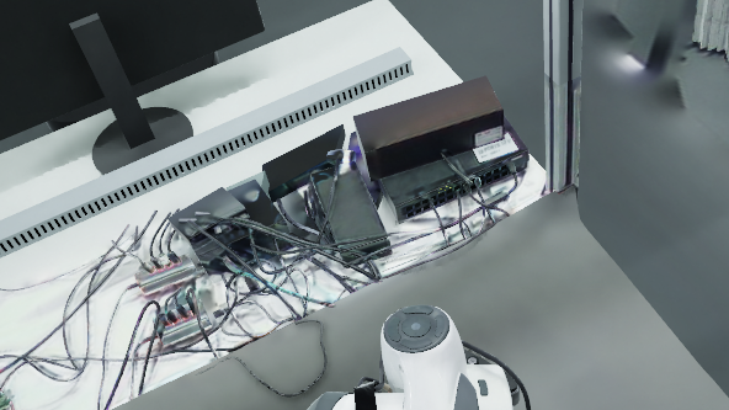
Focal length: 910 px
Q: which of the surface at <344, 116> and the surface at <394, 314> does the camera see from farther away
A: surface at <344, 116>
Q: Work out how far the dark box at <400, 123> is from the network switch at <499, 159>. Report lengths in feet. Just the number.
A: 0.6
Q: what's the real distance the surface at <28, 232> to the surface at <344, 116>
Report lengths in feet. Just the number.
A: 2.0
Q: The network switch at <499, 159>: less than 3.1 ft from camera?
A: Nope
Q: Range to the dark box at <400, 123> (feet)? Just the number.
A: 5.1
Q: How far is the surface at <542, 186> located from the surface at <134, 299> (feet)? Just the number.
A: 2.3
